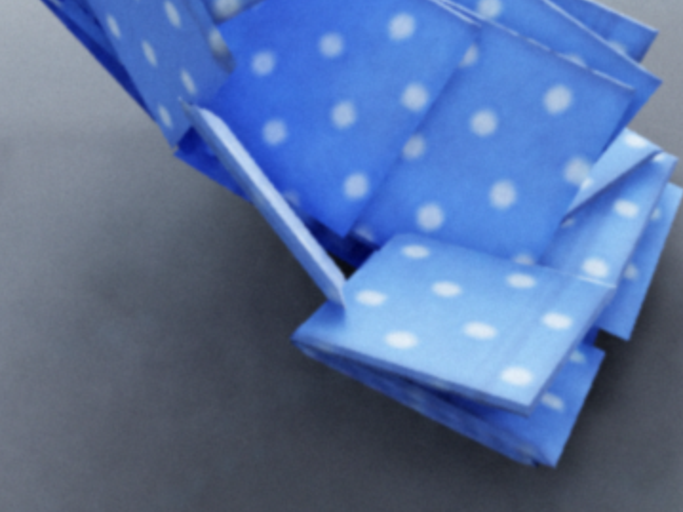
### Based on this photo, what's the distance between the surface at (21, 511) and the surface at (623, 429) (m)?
The distance is about 0.19 metres.

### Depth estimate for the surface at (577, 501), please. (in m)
Somewhere near 0.45 metres.

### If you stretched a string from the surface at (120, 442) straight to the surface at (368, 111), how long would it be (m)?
Just about 0.14 metres.

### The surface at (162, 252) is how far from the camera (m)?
Estimated at 0.52 metres.

